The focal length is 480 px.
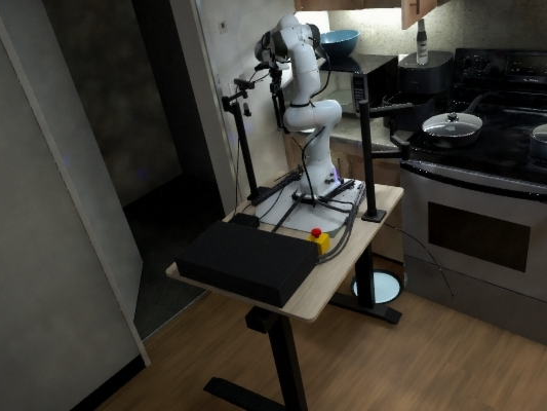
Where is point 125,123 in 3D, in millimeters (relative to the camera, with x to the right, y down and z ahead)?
(-1245, -688, 4048)

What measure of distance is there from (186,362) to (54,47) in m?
1.824

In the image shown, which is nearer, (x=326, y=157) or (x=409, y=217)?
(x=326, y=157)

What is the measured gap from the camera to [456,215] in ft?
7.362

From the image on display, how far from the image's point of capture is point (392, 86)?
2797mm

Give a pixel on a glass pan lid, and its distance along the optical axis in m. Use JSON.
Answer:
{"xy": [451, 120], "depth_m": 2.196}

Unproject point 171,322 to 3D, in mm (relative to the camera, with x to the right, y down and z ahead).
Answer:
(-606, 695, 2866)

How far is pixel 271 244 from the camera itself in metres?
1.828

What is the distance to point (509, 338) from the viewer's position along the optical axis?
2.360m

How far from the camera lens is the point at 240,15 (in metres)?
2.504

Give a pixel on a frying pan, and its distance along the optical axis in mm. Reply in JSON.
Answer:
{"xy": [463, 141], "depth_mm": 2130}

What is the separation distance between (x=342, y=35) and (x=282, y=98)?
71.4 cm

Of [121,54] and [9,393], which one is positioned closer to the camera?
[9,393]

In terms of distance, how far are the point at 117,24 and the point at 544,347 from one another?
3.599m

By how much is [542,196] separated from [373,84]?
110.8 centimetres

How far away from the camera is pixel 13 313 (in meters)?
1.994

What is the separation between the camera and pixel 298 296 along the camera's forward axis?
5.538 feet

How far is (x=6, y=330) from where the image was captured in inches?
78.28

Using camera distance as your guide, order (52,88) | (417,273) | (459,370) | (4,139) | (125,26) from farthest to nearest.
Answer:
(125,26), (417,273), (52,88), (459,370), (4,139)
